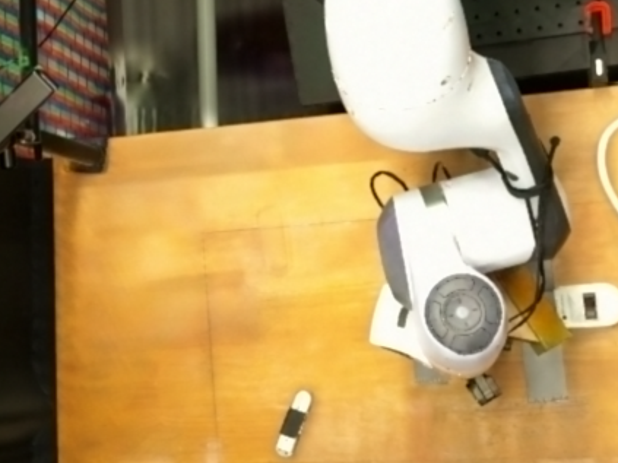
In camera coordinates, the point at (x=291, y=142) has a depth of 1.6 m.
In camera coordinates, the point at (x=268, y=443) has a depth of 1.6 m.
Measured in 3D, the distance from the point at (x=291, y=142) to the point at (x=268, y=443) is 0.4 m.
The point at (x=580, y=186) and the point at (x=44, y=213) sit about 0.8 m from each other.
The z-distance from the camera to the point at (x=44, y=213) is 1.7 m.
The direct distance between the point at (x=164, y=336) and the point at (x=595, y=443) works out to 0.6 m.
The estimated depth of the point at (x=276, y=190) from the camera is 1.6 m.
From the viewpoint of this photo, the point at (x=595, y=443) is 1.5 m away.
